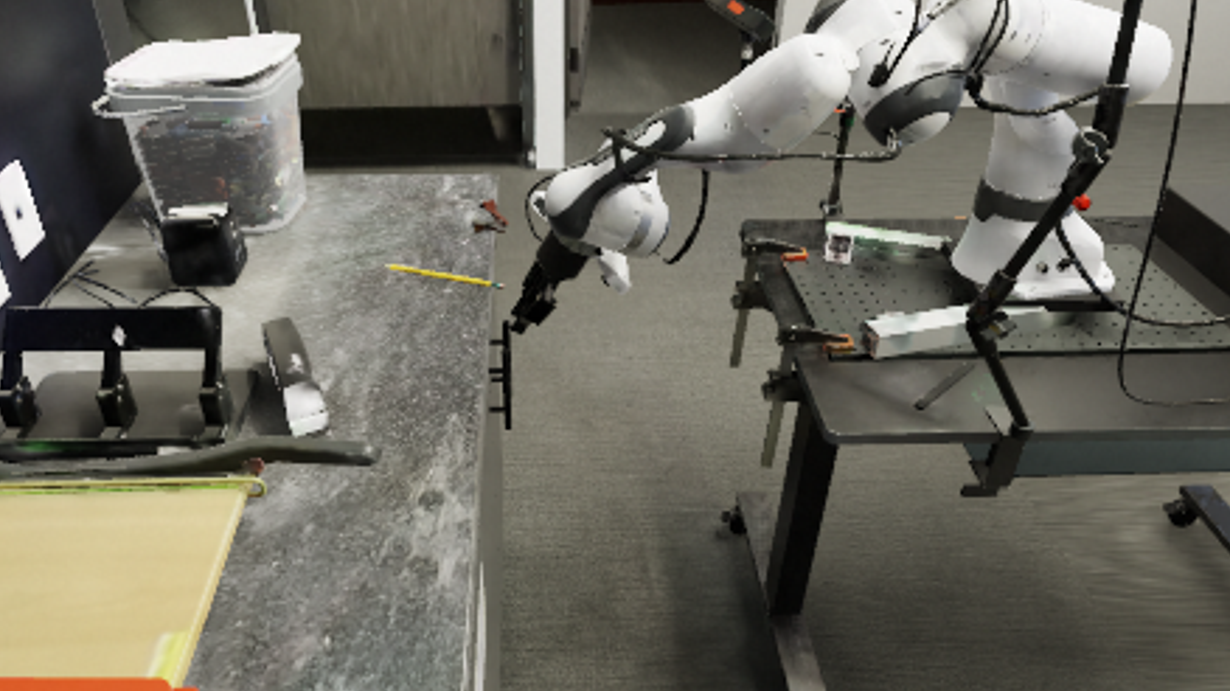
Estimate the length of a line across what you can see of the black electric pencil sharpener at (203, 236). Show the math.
True span ≈ 11.7 cm
Opposite edges: (203, 202), (203, 286)
Span in the image = 286 − 202 = 84 px
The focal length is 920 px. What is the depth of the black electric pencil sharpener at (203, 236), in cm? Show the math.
Depth = focal length × true span ÷ span in the image = 920 × 11.7 ÷ 84 = 128.1 cm
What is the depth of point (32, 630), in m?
0.76
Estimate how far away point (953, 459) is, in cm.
229.2
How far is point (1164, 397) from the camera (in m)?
1.24
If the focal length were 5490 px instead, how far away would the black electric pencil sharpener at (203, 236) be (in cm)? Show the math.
Depth = focal length × true span ÷ span in the image = 5490 × 11.7 ÷ 84 = 764.7 cm
